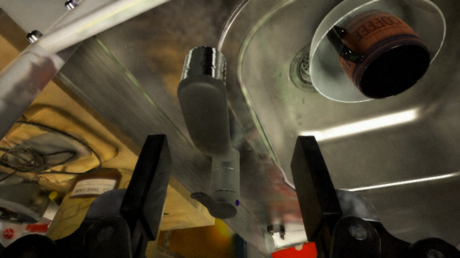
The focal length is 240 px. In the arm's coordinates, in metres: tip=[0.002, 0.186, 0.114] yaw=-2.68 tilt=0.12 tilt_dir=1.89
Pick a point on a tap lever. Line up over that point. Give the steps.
Tap lever: pixel (226, 211)
Going straight down, the gripper lands at: (233, 4)
Gap right in the picture ≈ -0.006 m
Gap up in the picture ≈ -0.216 m
Picture right, in the arm's axes = (cos(yaw), sin(yaw)) = (cos(-2.68), sin(-2.68)) = (-0.895, -0.445)
Picture up, in the arm's axes = (-sin(yaw), cos(yaw)) = (0.445, -0.895)
Move = gap right × picture right + gap up × picture up = -0.006 × (-0.895, -0.445) + (-0.216) × (0.445, -0.895) = (-0.091, 0.196) m
New position = tip + move = (0.002, 0.186) + (-0.091, 0.196) = (-0.089, 0.382) m
Length of the move = √((-0.091)² + 0.196²) = 0.216 m
Lined up before moving (within 0.02 m)? 0.216 ≥ 0.02, so no
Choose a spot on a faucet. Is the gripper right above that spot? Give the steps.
Faucet: pixel (205, 128)
Going straight down, the gripper lands at: (233, 4)
Gap right in the picture ≈ -0.015 m
Gap up in the picture ≈ -0.012 m
Picture right, in the arm's axes = (cos(yaw), sin(yaw)) = (cos(-2.68), sin(-2.68)) = (-0.895, -0.445)
Picture up, in the arm's axes = (-sin(yaw), cos(yaw)) = (0.445, -0.895)
Move = gap right × picture right + gap up × picture up = -0.015 × (-0.895, -0.445) + (-0.012) × (0.445, -0.895) = (0.008, 0.017) m
New position = tip + move = (0.002, 0.186) + (0.008, 0.017) = (0.010, 0.203) m
Length of the move = √(0.008² + 0.017²) = 0.019 m
Lined up (within 0.02 m)? 0.019 < 0.02, so yes
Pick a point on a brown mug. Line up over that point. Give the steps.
Brown mug: pixel (376, 61)
Going straight down, the gripper lands at: (233, 4)
Gap right in the picture ≈ 0.236 m
Gap up in the picture ≈ -0.134 m
Picture right, in the arm's axes = (cos(yaw), sin(yaw)) = (cos(-2.68), sin(-2.68)) = (-0.895, -0.445)
Picture up, in the arm's axes = (-sin(yaw), cos(yaw)) = (0.445, -0.895)
Move = gap right × picture right + gap up × picture up = 0.236 × (-0.895, -0.445) + (-0.134) × (0.445, -0.895) = (-0.271, 0.015) m
New position = tip + move = (0.002, 0.186) + (-0.271, 0.015) = (-0.269, 0.201) m
Length of the move = √((-0.271)² + 0.015²) = 0.271 m
Lined up before moving (within 0.02 m)? 0.271 ≥ 0.02, so no
